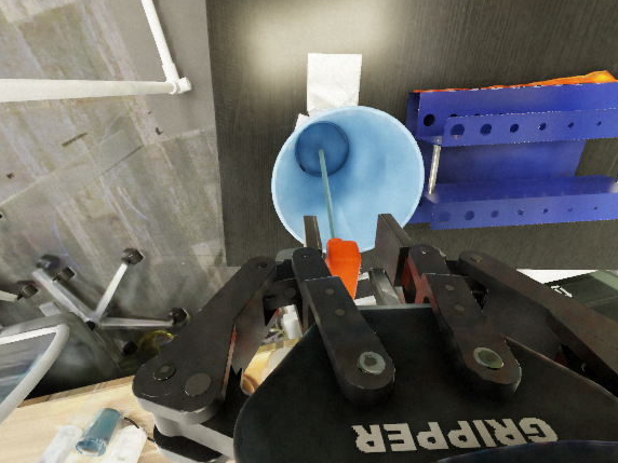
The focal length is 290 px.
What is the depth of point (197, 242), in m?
1.39
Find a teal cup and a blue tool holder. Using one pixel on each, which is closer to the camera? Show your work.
Teal cup: at (86, 445), depth ≈ 79.0 cm
Blue tool holder: at (466, 179), depth ≈ 31.2 cm
Depths: 31.2 < 79.0
Closer: blue tool holder
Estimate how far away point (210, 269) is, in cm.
145.4
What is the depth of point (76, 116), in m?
1.14
